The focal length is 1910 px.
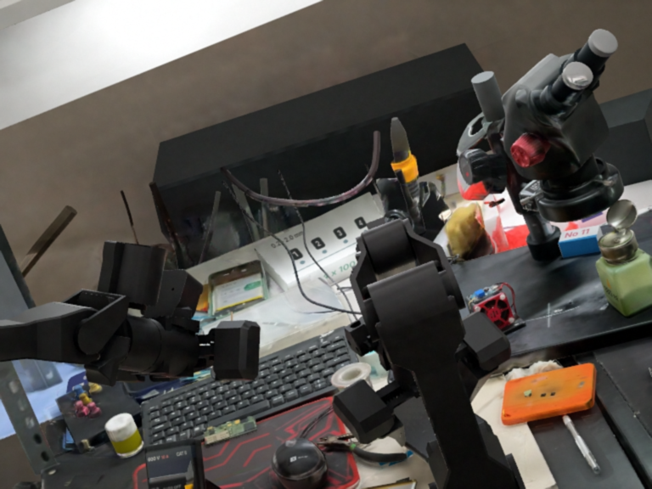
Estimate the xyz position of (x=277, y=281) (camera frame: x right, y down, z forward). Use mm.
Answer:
(-67, 51, 2621)

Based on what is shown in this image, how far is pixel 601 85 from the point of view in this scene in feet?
10.163

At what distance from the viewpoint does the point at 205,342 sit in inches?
79.81

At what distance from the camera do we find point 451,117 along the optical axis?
285.3 centimetres

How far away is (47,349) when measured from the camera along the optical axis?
1.872 m

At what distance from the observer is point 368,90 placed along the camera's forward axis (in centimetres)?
295.4

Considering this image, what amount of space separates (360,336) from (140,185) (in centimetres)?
118.9

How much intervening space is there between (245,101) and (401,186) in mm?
665

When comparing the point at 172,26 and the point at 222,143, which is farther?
the point at 222,143

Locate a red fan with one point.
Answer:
(503, 317)

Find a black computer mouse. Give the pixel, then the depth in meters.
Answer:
(309, 473), 2.068 meters

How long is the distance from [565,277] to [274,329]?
1.272 ft

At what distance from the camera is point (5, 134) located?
3.014m

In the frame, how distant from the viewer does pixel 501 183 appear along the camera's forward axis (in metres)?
2.242

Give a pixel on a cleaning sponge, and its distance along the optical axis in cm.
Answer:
(470, 217), 244.3 cm

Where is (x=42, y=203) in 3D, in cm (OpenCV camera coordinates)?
(-45.5, -6.6, 306.6)

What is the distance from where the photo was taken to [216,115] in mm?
3042

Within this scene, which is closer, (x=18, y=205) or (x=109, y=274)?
(x=109, y=274)

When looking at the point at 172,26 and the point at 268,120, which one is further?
the point at 268,120

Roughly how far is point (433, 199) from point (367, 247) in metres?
0.864
